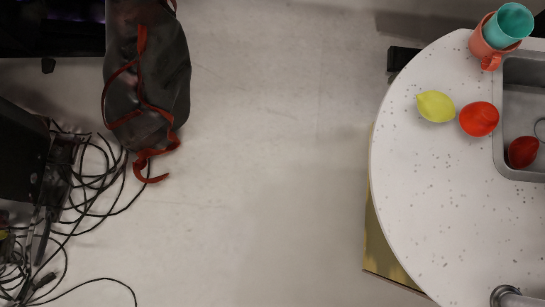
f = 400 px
the red toy tomato at (529, 146) z distance from camera (mm): 570
the yellow lemon at (433, 109) z distance from camera (mm): 505
the teal cup at (513, 16) z distance from camera (mm): 519
the point at (268, 38) z distance from camera (mm): 1146
the point at (357, 89) z distance from camera (mm): 1134
the backpack at (138, 105) z distance from camera (mm): 880
